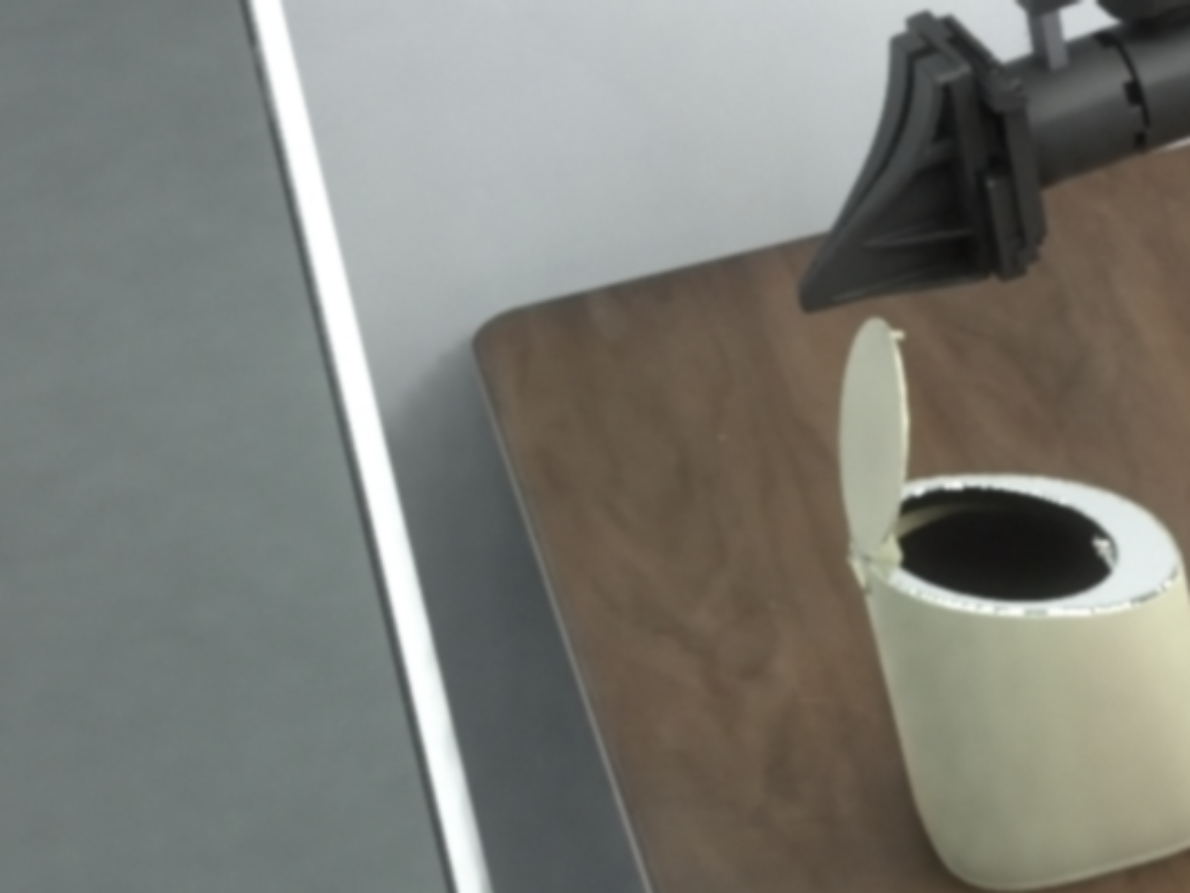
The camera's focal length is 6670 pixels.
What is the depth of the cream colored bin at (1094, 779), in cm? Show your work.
Actual size ≈ 14.2 cm
Opposite edges: (872, 624), (1174, 540)
Size in pixels = √((1174 − 872)² + (624 − 540)²) = 313 px
Distance = focal length × actual size / size in pixels = 6670 × 14.2 / 313 = 302.6 cm
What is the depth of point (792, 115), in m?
3.44
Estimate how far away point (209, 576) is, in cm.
474.7
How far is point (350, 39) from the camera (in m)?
3.37
